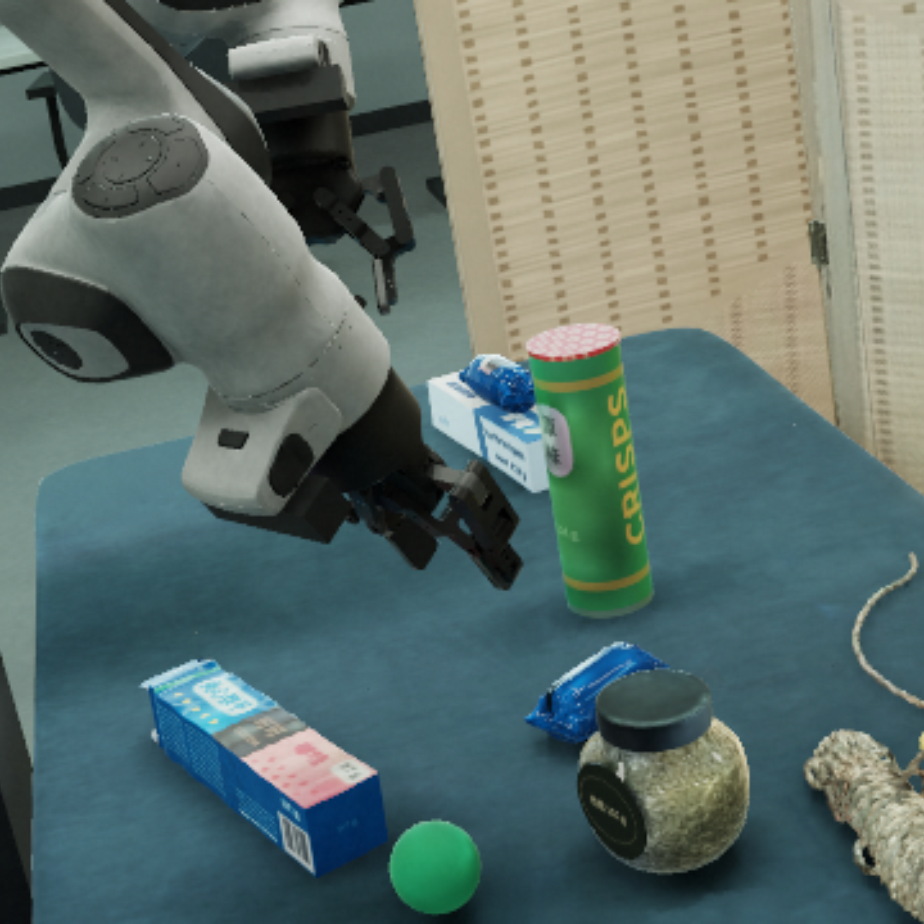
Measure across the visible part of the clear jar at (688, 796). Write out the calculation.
Actual size: about 9.5 cm
Edge pixels: (583, 808), (749, 790)
Size in the image = sqrt((749 - 583)^2 + (808 - 790)^2) = 167 px
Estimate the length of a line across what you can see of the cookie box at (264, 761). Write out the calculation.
Actual size: about 7.3 cm
Edge pixels: (228, 806), (299, 719)
Size in the image = sqrt((299 - 228)^2 + (806 - 719)^2) = 112 px
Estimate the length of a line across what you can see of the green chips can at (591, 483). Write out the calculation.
Actual size: about 6.4 cm
Edge pixels: (549, 490), (638, 477)
Size in the image = sqrt((638 - 549)^2 + (490 - 477)^2) = 90 px
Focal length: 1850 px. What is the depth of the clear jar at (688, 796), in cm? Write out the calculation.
Depth = focal length * actual size / size in the image = 1850 * 9.5 / 167 = 105.2 cm
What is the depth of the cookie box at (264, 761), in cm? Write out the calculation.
Depth = focal length * actual size / size in the image = 1850 * 7.3 / 112 = 120.6 cm
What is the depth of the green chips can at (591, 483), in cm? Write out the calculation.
Depth = focal length * actual size / size in the image = 1850 * 6.4 / 90 = 131.6 cm
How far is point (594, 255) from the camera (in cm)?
214.9
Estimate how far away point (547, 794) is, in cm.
115.0
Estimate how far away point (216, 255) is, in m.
0.886
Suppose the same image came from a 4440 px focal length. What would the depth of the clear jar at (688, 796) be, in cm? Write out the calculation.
Depth = focal length * actual size / size in the image = 4440 * 9.5 / 167 = 252.6 cm
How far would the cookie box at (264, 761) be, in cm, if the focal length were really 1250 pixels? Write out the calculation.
Depth = focal length * actual size / size in the image = 1250 * 7.3 / 112 = 81.5 cm
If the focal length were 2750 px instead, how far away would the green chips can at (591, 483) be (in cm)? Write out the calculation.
Depth = focal length * actual size / size in the image = 2750 * 6.4 / 90 = 195.6 cm
